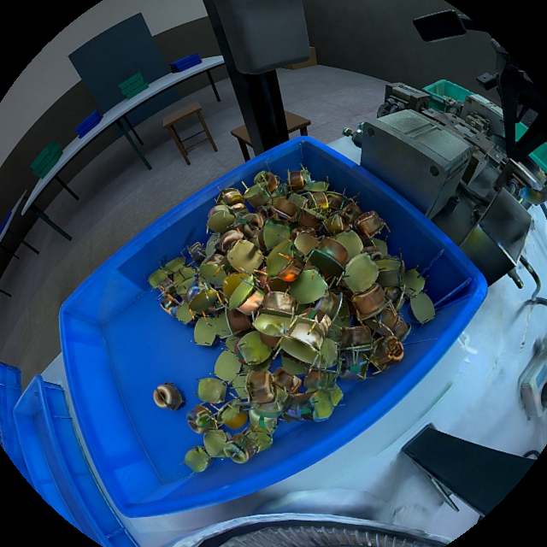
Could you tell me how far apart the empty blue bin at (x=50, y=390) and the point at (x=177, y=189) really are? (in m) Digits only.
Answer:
1.668
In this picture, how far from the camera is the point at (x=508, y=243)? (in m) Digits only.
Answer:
0.119
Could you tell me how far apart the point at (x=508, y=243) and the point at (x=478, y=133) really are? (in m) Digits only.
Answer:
0.233
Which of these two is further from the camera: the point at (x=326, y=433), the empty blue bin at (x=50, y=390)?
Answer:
empty blue bin at (x=50, y=390)
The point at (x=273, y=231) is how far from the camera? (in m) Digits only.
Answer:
0.191
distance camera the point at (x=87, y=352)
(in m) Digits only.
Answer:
0.218
